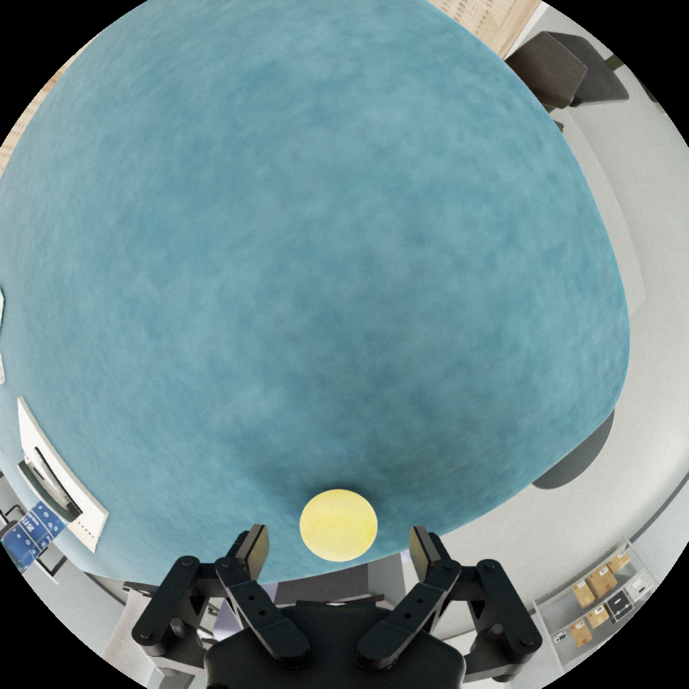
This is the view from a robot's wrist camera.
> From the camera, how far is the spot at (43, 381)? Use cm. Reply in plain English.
Close to 17.2 cm.
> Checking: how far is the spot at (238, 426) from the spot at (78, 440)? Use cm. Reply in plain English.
It comes to 23.0 cm.
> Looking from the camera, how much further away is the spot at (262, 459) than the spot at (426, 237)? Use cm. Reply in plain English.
Around 3.6 cm, I think.
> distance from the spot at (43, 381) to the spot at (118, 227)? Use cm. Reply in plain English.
Best guess: 22.3 cm.
